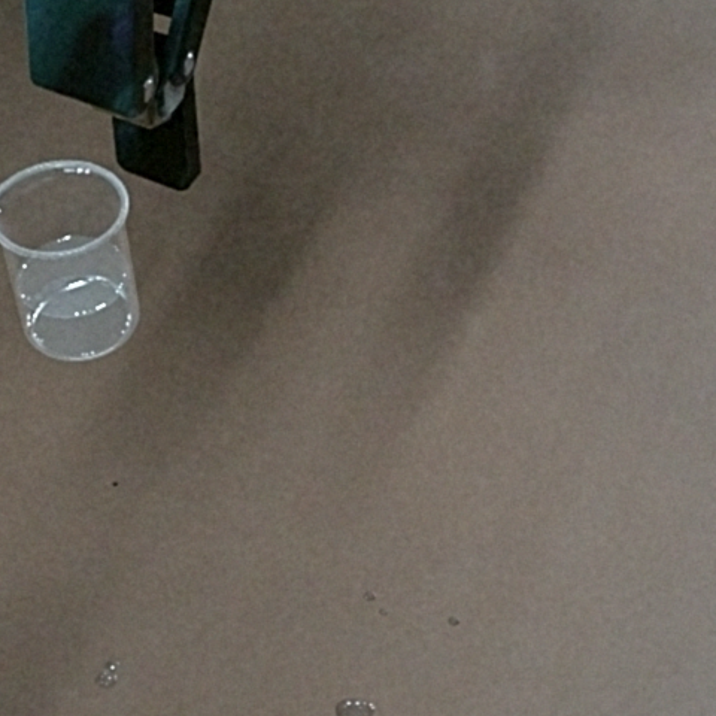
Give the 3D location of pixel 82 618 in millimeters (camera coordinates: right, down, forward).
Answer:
(-90, 85, 528)

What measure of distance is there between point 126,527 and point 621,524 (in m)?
0.17

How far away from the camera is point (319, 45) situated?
72.4cm

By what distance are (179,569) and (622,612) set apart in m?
0.15

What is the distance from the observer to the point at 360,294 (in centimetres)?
62.2

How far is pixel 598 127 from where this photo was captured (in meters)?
0.69

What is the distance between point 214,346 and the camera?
1.987 feet

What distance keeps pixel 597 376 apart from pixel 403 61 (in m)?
0.20

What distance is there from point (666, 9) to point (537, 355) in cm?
22.2

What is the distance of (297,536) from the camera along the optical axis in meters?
0.55

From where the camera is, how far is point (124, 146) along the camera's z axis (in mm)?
418

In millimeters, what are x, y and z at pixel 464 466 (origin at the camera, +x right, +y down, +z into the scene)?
(37, 38, 567)

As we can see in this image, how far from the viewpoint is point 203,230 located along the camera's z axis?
647 millimetres

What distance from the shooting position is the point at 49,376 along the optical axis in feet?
1.96
